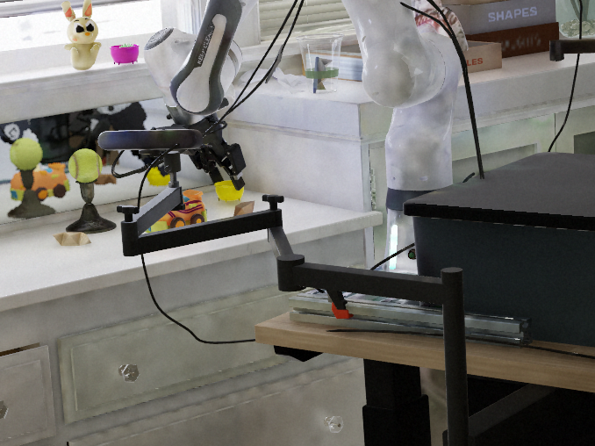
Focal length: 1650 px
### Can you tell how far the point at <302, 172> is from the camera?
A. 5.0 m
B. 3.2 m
B

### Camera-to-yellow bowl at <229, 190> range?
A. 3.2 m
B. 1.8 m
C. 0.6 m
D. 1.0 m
A

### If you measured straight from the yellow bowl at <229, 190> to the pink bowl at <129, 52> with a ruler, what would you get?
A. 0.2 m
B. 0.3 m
B

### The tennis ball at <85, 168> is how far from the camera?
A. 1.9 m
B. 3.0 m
B

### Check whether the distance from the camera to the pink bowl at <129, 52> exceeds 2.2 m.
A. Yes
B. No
A

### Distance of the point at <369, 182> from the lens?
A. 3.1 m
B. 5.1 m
A

